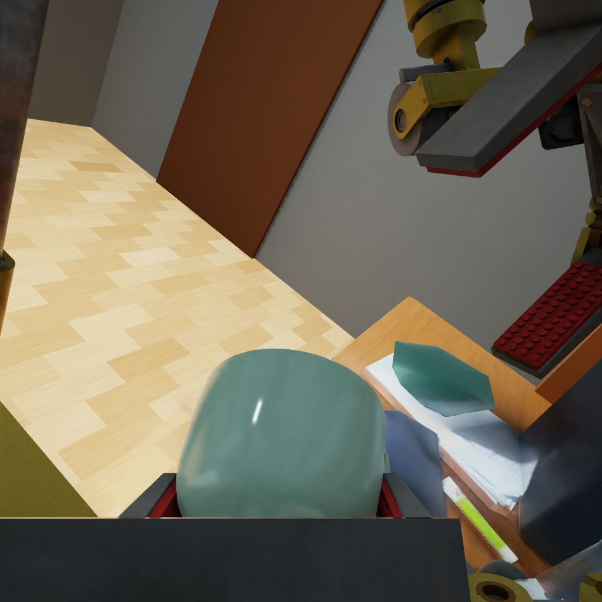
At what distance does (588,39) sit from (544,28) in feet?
0.07

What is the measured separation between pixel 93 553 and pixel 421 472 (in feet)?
1.77

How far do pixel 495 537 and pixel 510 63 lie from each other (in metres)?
0.50

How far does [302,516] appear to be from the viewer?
108 millimetres

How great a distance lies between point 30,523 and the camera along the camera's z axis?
0.02 m

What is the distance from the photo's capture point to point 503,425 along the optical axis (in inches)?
27.77

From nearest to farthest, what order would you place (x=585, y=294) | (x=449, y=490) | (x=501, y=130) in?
(x=501, y=130) → (x=585, y=294) → (x=449, y=490)

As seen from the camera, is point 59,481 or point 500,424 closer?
point 500,424

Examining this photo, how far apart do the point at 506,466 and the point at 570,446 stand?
9.4 cm

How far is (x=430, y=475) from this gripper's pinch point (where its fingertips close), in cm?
42.3

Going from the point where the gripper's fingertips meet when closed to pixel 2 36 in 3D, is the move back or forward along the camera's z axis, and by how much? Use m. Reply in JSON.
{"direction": "forward", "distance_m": 0.164}

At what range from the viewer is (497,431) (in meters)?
0.68

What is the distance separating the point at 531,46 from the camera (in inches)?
5.56

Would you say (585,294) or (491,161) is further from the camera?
(585,294)

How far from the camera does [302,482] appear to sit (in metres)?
0.11

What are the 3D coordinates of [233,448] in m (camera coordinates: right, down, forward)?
(-0.017, 0.037, 0.112)

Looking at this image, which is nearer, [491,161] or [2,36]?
[491,161]

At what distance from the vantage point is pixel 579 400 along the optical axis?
60.1 cm

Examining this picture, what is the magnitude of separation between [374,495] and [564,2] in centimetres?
15.4

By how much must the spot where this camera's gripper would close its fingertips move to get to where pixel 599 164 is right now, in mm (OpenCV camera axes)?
(125, -119, 39)

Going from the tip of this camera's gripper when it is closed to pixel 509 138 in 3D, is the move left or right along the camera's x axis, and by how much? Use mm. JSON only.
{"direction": "right", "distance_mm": 64}

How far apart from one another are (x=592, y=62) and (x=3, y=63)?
360 mm

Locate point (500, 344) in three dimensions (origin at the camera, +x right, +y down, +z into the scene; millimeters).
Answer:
(83, 18, 185)

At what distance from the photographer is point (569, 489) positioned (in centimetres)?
49.8

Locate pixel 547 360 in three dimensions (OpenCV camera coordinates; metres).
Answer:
(0.095, 0.023, 0.172)

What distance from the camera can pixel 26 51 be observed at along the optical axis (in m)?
0.32

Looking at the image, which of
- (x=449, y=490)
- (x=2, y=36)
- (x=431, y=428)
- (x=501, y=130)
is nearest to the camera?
(x=501, y=130)
